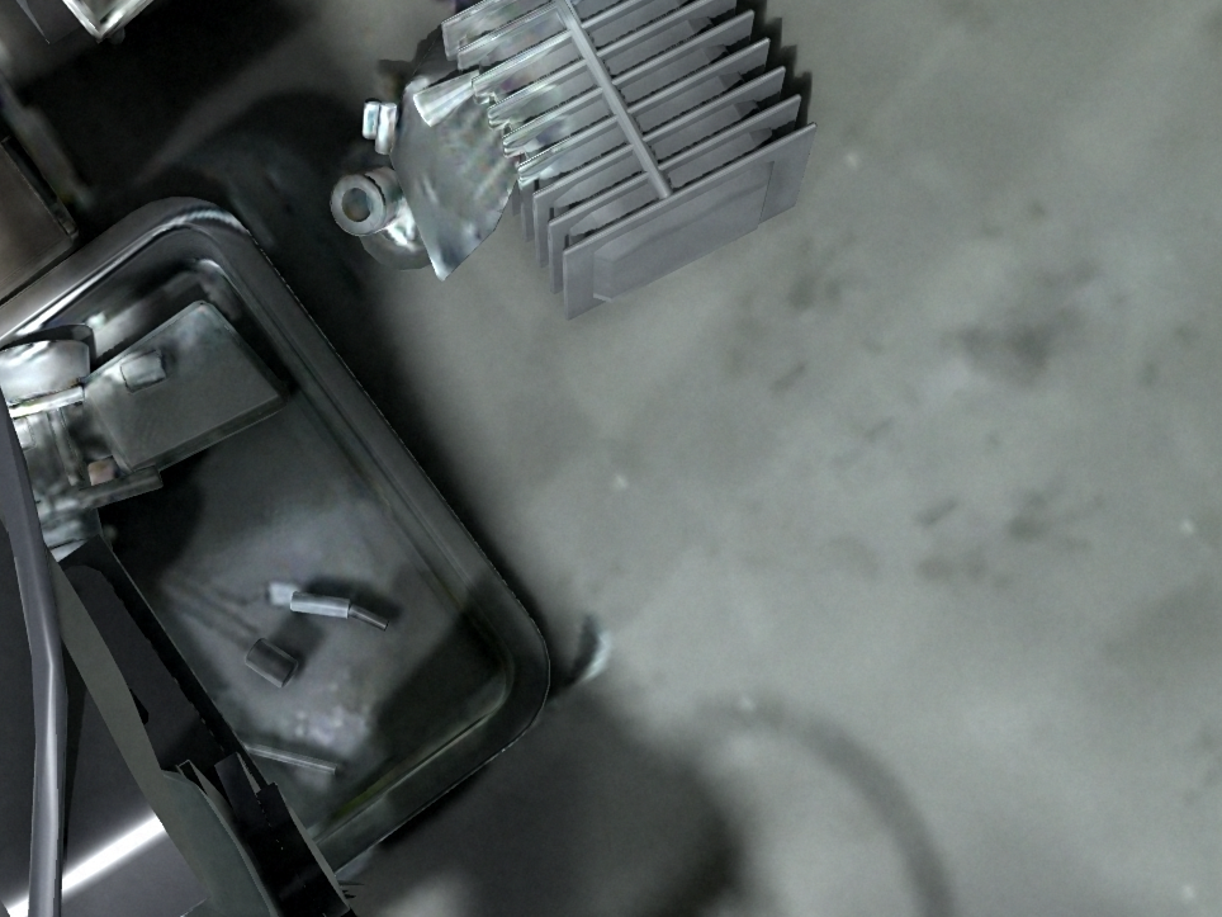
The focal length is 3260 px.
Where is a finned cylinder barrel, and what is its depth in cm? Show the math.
Pixel: (656, 84)
Endpoints: (362, 244), (770, 39)
Size in the image = √((770 − 362)² + (244 − 39)²) = 457 px
Physical size ≈ 18.5 cm
Depth = focal length × physical size ÷ size in the image = 3260 × 18.5 ÷ 457 = 132.0 cm
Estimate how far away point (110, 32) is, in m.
1.260
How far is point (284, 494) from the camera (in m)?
1.344
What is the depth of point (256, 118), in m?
1.379
